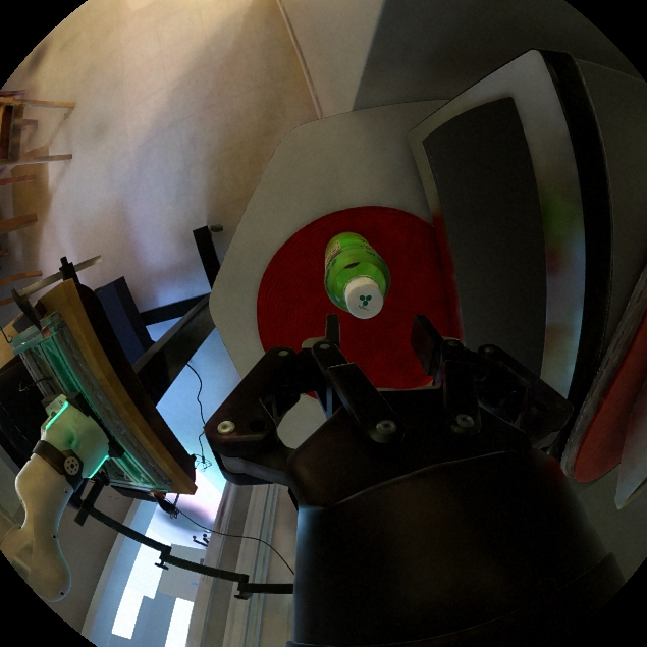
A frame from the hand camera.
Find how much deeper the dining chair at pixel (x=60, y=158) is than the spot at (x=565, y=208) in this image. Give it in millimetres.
Approximately 683 millimetres.
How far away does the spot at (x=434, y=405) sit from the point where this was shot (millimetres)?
90 millimetres, roughly.
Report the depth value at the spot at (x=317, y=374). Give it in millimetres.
Roughly 124 millimetres from the viewpoint.
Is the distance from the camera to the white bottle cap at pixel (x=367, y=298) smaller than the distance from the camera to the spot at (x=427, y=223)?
Yes.
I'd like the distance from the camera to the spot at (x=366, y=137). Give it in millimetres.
Depth: 329 millimetres.
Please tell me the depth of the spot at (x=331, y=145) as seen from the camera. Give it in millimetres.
It's 336 millimetres away.
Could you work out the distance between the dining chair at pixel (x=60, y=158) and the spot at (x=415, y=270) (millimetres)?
The distance is about 1790 millimetres.
